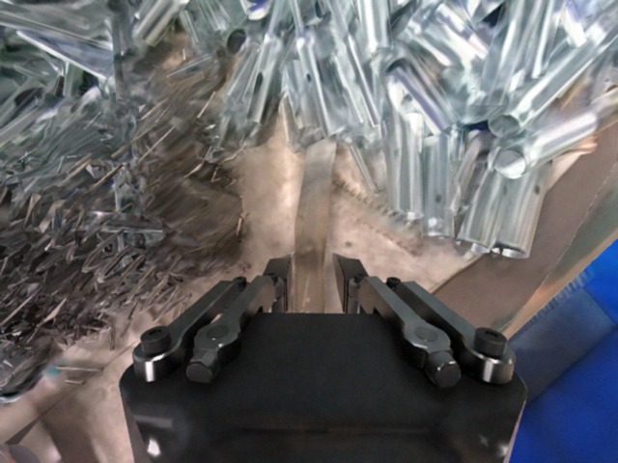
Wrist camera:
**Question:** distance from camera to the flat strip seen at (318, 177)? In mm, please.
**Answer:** 183 mm.

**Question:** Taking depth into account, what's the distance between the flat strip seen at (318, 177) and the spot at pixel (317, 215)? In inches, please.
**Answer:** 1.2 in.

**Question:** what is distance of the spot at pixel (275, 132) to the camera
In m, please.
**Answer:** 0.199 m.

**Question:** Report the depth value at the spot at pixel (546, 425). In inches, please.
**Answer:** 16.4 in.

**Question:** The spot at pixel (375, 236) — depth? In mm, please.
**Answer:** 183 mm.

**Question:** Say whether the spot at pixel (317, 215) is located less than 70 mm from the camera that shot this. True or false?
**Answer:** False.

